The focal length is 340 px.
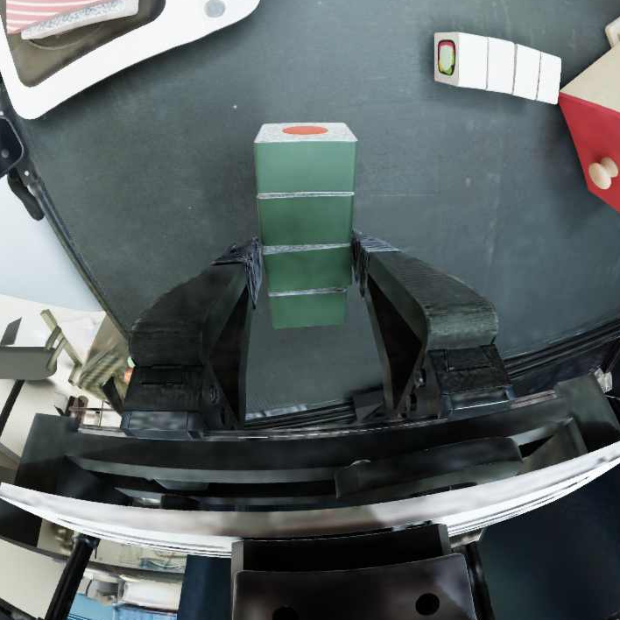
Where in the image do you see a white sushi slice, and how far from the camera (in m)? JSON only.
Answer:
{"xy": [524, 82], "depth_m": 0.158}

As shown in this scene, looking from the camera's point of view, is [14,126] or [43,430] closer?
[43,430]

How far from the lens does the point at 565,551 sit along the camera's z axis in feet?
1.102

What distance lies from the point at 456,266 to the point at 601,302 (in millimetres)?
298

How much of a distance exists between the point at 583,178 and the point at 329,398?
1.300 feet

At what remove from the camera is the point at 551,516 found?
15.40 inches

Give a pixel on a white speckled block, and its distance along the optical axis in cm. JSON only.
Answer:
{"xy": [50, 28], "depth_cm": 9.8}

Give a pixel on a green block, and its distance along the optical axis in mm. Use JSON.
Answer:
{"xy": [298, 154], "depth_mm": 110}

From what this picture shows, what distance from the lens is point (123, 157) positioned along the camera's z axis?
0.679 ft

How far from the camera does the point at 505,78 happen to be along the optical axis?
0.157 m

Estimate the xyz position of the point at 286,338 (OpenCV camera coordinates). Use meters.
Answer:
(-0.024, 0.029, 0.347)

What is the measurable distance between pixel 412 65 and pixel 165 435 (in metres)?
0.252

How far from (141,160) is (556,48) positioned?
34.6 cm

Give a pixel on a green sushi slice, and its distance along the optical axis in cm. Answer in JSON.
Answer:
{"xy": [313, 260], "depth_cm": 14.0}

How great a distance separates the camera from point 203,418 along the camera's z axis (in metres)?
0.069

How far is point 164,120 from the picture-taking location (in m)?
0.195

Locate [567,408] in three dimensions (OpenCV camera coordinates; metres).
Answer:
(0.062, 0.024, 0.062)

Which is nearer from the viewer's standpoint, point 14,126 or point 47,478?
point 47,478

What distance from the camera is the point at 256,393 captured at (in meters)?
0.408

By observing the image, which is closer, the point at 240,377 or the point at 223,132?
the point at 240,377

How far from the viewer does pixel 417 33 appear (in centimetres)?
16.8
